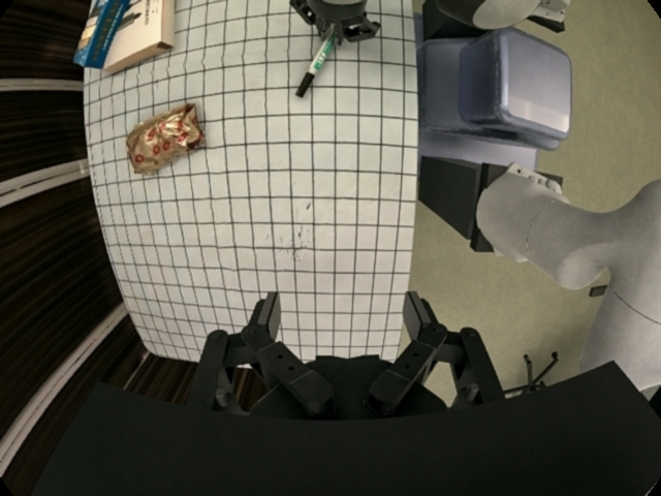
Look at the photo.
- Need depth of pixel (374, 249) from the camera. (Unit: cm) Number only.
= 51.4
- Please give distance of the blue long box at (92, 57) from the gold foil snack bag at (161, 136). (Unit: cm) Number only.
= 23.9
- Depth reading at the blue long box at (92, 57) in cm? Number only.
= 28.5
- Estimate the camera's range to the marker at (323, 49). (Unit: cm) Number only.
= 36.2
